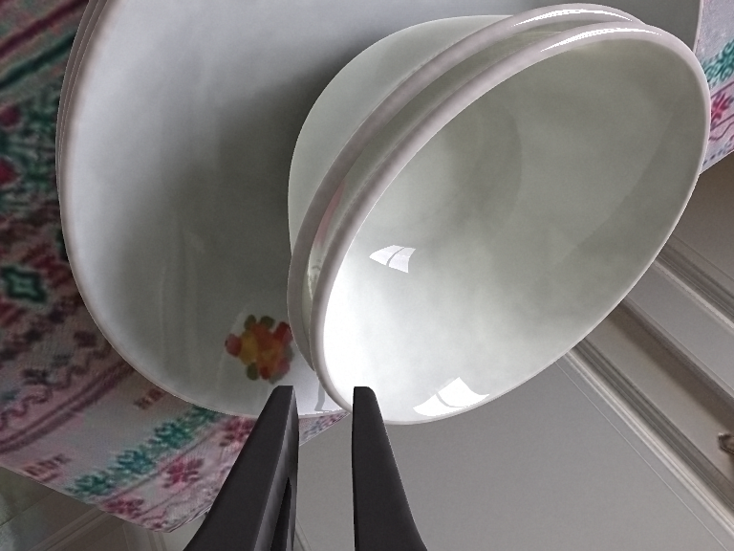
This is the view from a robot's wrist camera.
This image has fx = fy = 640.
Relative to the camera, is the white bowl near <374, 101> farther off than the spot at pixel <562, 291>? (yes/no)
No.
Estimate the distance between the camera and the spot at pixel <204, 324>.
Approx. 17.9 cm.
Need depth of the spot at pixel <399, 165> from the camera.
Approx. 10.6 cm.
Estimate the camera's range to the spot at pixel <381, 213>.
Approx. 18.2 cm.
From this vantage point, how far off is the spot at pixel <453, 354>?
Approx. 18.3 cm.
